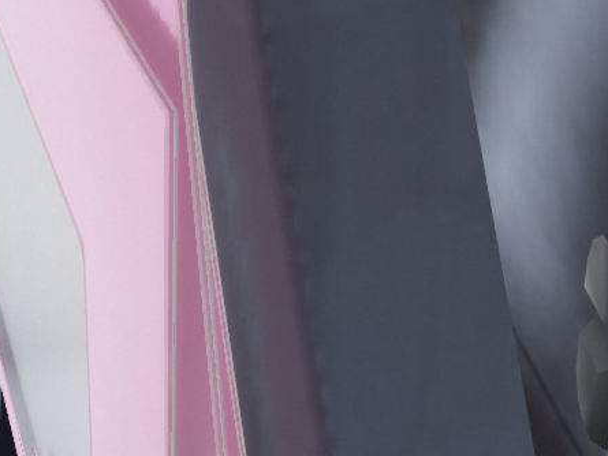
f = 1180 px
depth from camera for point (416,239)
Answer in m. 0.18 m
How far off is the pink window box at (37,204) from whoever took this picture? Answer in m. 0.19 m
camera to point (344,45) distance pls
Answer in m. 0.18 m
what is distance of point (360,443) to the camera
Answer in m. 0.18 m
